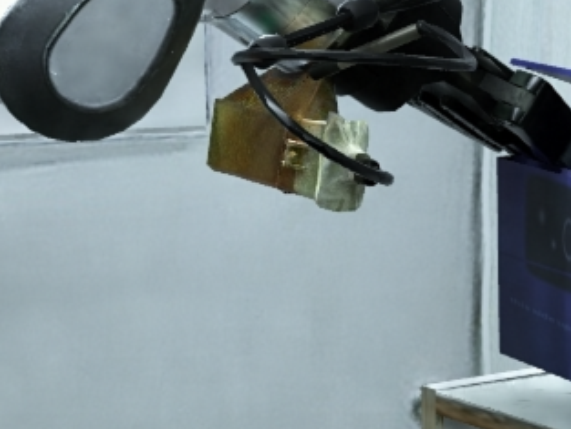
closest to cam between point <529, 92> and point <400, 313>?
Point <529, 92>.
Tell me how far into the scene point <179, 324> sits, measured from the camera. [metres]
2.78 m.
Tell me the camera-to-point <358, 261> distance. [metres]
2.87 m.
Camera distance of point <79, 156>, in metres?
2.70 m.
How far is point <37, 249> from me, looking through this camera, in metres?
2.69 m.
